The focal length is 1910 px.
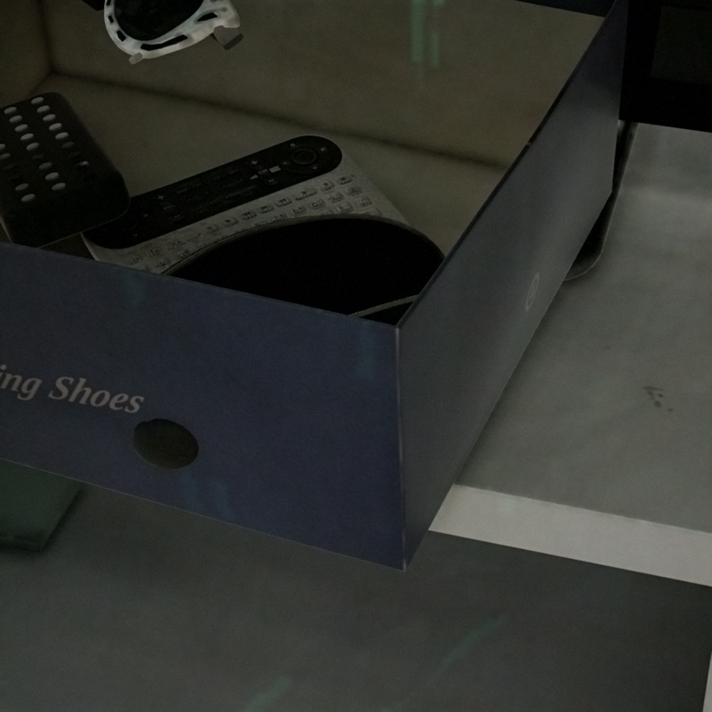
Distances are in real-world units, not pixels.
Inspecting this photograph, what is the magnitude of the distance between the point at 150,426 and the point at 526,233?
0.168m

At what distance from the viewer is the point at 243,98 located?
3.147 ft

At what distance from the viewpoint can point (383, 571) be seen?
101.6 cm

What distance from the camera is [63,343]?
0.706 meters

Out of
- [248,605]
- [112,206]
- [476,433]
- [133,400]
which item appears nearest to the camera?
[133,400]

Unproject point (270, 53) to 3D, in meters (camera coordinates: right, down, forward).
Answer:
(-0.042, -0.148, 0.935)

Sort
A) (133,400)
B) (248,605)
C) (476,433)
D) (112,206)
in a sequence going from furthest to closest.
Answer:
(248,605) → (112,206) → (476,433) → (133,400)

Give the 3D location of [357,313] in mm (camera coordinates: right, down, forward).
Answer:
(0, -16, 725)

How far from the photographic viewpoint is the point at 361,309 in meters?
0.808

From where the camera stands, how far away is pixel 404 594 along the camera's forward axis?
1.001 m

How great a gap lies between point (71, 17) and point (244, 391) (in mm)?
353

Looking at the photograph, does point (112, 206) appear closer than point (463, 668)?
Yes

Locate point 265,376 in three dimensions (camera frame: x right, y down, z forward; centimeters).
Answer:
(-3.2, 0.7, 68.0)

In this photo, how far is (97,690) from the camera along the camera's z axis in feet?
3.085

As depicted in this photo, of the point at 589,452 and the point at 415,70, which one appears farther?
the point at 415,70

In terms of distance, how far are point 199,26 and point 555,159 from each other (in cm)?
15.8

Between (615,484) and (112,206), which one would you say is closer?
(615,484)

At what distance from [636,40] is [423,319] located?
1.016 ft

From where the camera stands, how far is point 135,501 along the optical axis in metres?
1.064

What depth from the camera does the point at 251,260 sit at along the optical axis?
78.6cm

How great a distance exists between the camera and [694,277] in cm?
88.7

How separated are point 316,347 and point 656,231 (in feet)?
1.010

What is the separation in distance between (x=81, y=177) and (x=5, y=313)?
14.2cm
